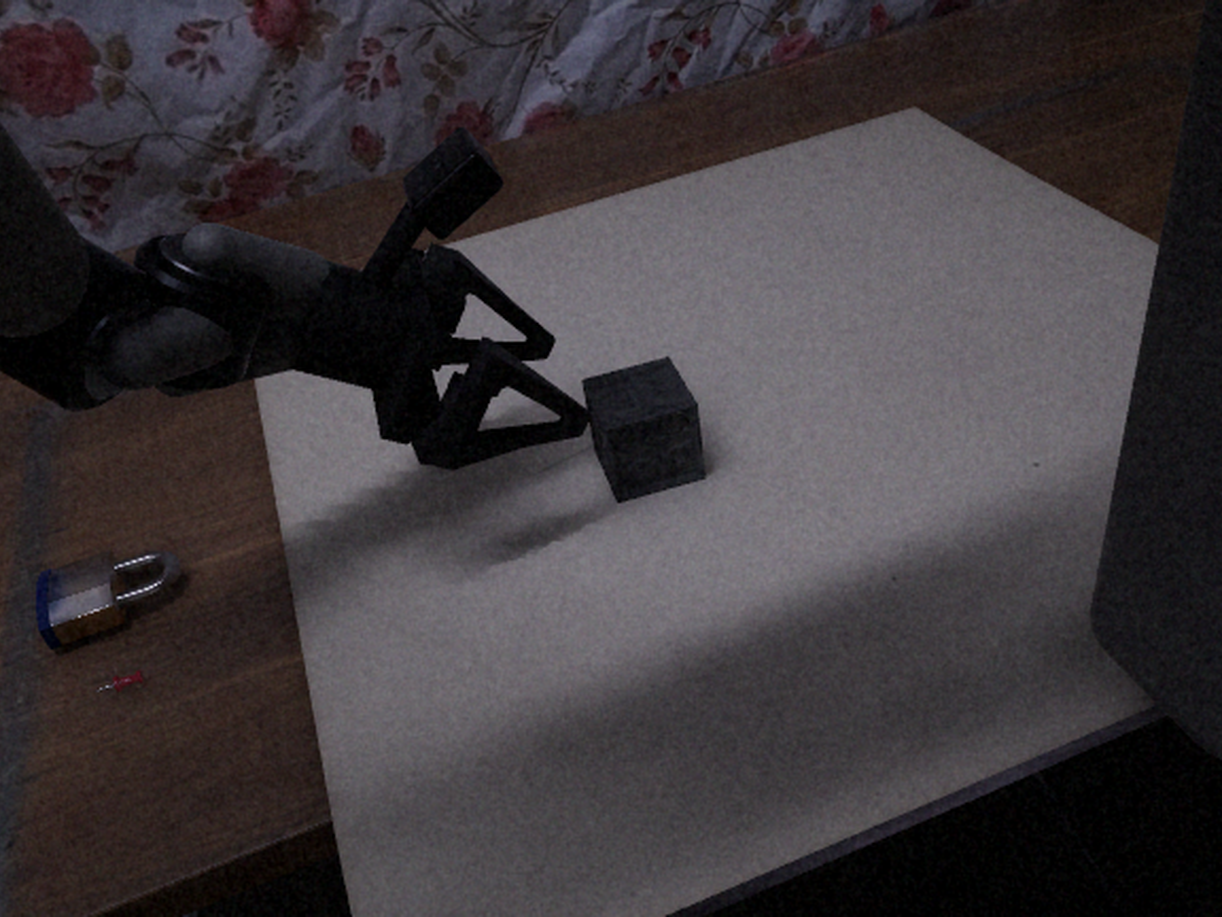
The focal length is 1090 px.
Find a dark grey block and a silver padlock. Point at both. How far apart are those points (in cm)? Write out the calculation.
Dark grey block: pixel (652, 459), depth ≈ 61.5 cm
Silver padlock: pixel (100, 606), depth ≈ 60.6 cm
Offset in the image plane ≈ 31.7 cm
Depth offset = 61.5 - 60.6 = 0.9 cm
Total distance = sqrt(offset in the image plane^2 + depth offset^2) = sqrt(31.7^2 + 0.9^2) = 31.7 cm
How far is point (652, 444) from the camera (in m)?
0.61
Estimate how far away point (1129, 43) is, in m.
1.09
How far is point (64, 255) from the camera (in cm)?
38.9
